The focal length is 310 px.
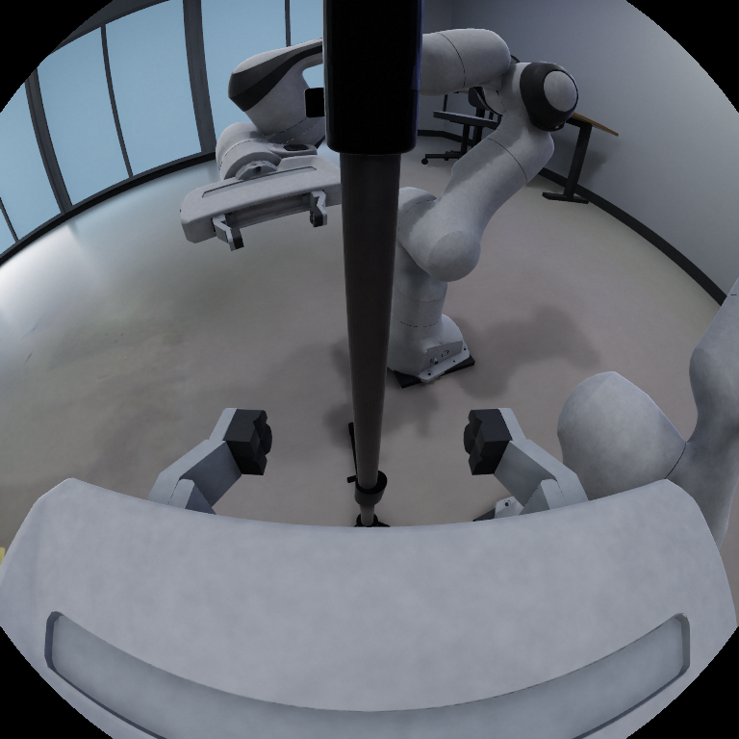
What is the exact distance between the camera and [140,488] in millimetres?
520

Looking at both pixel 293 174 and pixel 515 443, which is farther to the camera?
pixel 293 174

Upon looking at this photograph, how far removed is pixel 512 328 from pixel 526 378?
18.9cm

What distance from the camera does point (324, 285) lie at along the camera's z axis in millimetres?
965

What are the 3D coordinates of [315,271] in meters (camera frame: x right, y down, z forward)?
(-0.187, -0.336, 1.018)

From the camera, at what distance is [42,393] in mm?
661

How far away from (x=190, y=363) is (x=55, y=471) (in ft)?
1.764

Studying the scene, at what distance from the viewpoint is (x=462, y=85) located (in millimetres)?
309

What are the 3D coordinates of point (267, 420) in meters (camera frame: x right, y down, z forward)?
(-0.222, 0.113, 0.648)

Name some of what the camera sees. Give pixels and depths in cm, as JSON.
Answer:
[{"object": "dark tripod", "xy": [386, 41], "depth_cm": 4.7}]

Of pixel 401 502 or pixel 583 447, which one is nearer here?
pixel 583 447

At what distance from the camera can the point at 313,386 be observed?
0.710 m

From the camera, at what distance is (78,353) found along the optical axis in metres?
0.780

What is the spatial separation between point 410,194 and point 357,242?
0.478 m

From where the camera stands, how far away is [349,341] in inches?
5.78

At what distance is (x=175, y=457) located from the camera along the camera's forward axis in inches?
22.71

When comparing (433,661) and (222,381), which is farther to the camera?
(222,381)

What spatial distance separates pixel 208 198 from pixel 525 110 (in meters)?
0.476
